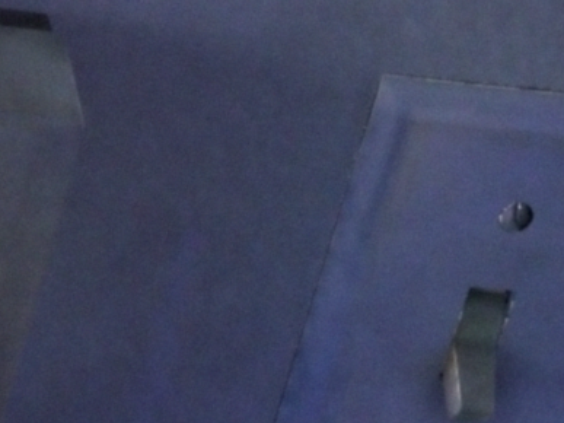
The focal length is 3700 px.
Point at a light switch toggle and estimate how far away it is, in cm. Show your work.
Location: (470, 350)
Edges: (447, 352), (495, 357)
Apparent size = √((495 − 447)² + (357 − 352)²) = 48 px
True size ≈ 1.0 cm
Distance from the camera = focal length × true size ÷ apparent size = 3700 × 1.0 ÷ 48 = 77.1 cm
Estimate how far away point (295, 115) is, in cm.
72.7
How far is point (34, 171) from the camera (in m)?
0.67
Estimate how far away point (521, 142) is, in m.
0.74
